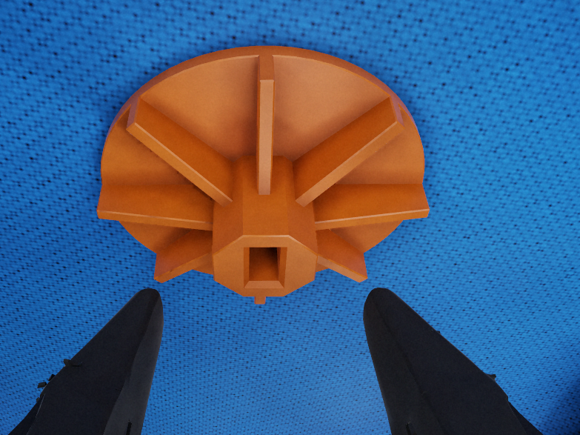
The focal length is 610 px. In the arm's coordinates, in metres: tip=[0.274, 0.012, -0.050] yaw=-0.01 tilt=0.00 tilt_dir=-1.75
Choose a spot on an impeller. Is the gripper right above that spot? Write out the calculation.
Impeller: at (222, 162)
Where the gripper would land: (259, 170)
Error right in the image ≈ -0.009 m
Error up in the image ≈ 0.009 m
Image right, in the arm's axes = (cos(yaw), sin(yaw)) = (cos(-0.01), sin(-0.01)) = (1.000, -0.010)
Image up, in the arm's axes = (-sin(yaw), cos(yaw)) = (0.010, 1.000)
Move = error right · image right + error up · image up = -0.009 · (1.000, -0.010) + 0.009 · (0.010, 1.000) = (-0.009, 0.009) m
Target = tip + move = (0.274, 0.012) + (-0.009, 0.009) = (0.265, 0.021) m
Distance to move = √((-0.009)² + 0.009²) = 0.013 m
Lined up (within 0.02 m)? 0.013 < 0.02, so yes
